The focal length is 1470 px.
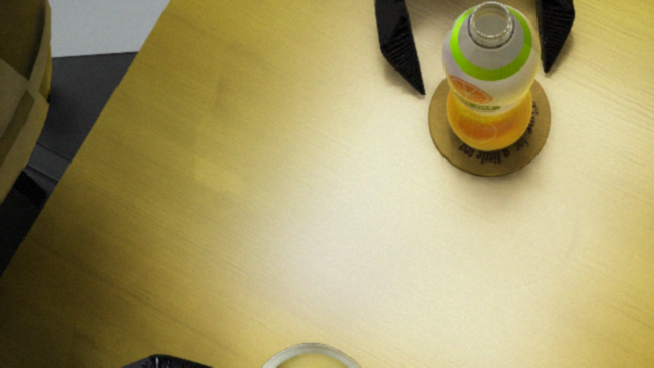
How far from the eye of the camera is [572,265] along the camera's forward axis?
1.116 m

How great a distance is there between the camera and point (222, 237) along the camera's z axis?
3.771 feet

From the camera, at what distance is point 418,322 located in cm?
111.6

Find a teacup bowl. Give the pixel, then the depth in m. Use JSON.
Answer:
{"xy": [337, 355], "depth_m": 1.058}

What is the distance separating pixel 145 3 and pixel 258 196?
0.919 meters

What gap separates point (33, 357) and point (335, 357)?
0.812 feet

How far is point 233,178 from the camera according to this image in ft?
3.809

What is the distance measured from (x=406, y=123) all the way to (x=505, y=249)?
128 mm

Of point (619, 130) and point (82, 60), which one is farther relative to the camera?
point (82, 60)

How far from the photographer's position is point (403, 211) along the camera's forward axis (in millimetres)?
1140

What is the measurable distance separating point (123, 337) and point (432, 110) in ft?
0.980

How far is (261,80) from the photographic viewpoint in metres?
1.180

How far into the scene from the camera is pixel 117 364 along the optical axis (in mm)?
1131

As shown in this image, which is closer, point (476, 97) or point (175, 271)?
point (476, 97)

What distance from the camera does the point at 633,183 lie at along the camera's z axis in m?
1.128

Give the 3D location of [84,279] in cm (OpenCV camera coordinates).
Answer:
(-19.0, 7.5, 115.2)

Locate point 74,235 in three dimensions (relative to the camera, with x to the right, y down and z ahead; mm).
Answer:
(-200, 41, 1162)

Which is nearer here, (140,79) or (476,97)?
(476,97)
